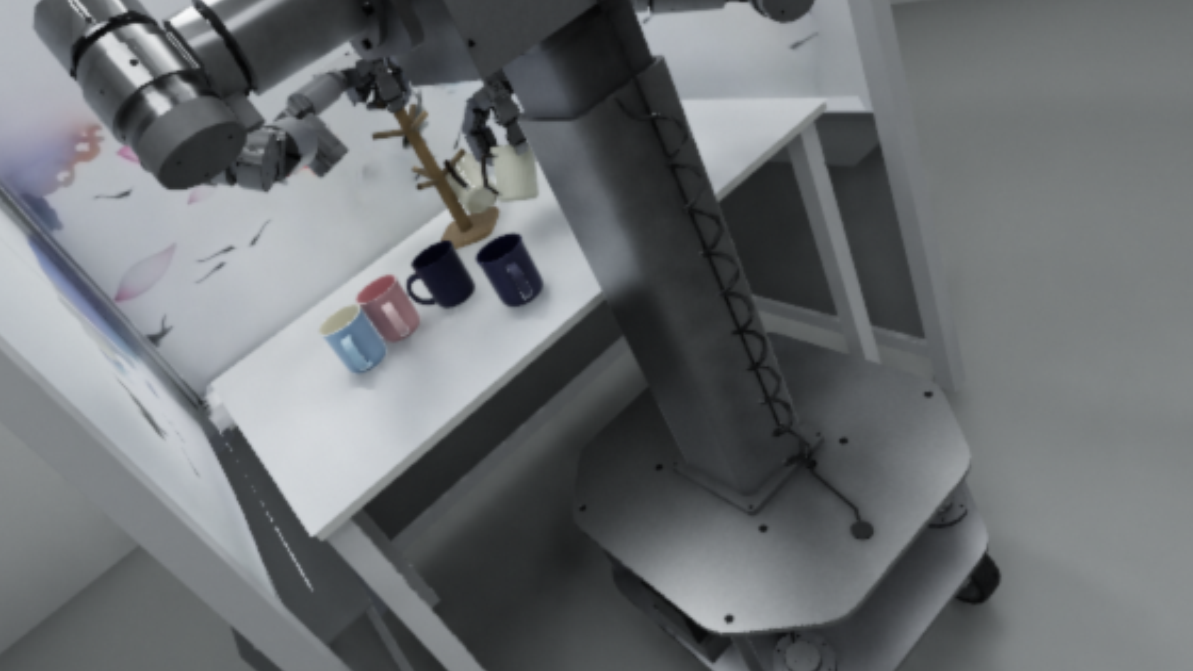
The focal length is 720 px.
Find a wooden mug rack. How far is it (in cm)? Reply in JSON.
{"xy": [474, 222], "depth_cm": 150.2}
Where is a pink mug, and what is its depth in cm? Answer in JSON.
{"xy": [384, 301], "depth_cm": 120.8}
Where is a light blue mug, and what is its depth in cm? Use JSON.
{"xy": [354, 344], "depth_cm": 118.5}
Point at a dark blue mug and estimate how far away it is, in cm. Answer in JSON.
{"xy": [499, 254], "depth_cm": 118.1}
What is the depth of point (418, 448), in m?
0.984
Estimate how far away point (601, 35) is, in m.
0.763
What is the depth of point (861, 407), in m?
1.113
